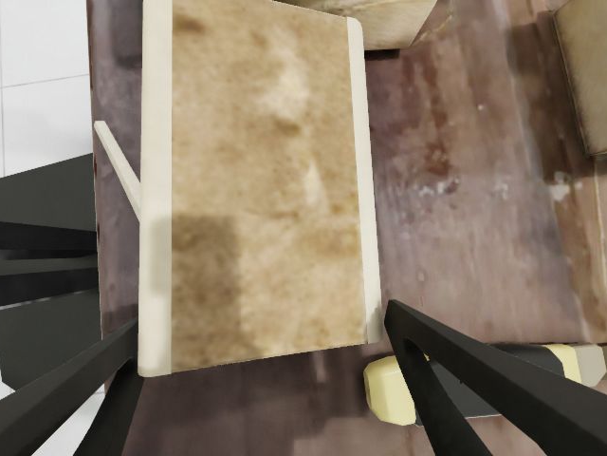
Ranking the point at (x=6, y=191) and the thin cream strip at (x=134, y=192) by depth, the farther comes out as the point at (x=6, y=191).
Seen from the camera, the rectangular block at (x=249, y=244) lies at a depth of 9.4 cm.
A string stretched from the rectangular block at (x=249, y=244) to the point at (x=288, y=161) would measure 3.8 cm.
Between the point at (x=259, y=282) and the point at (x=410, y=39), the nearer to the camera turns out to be the point at (x=259, y=282).
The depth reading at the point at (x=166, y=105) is 8.7 cm.
